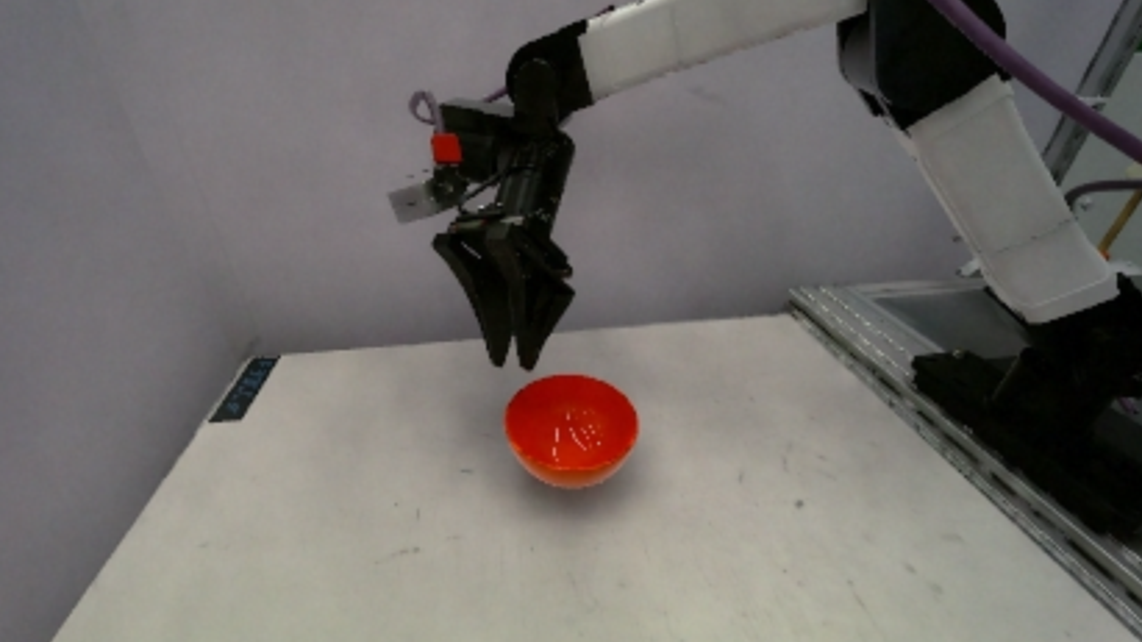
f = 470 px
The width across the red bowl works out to 4 in.
